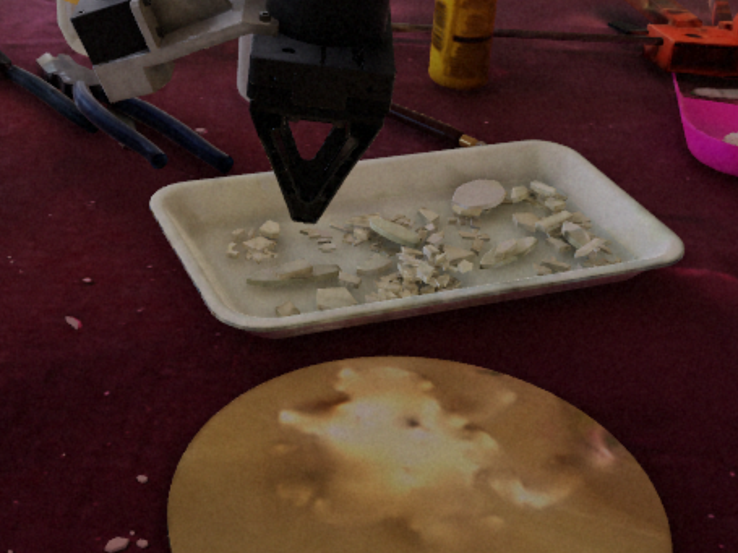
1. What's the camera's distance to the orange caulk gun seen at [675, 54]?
936 millimeters
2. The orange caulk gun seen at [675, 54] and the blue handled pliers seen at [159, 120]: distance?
429 millimeters
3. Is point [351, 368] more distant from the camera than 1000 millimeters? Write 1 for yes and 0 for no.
0
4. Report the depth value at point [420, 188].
711 millimeters
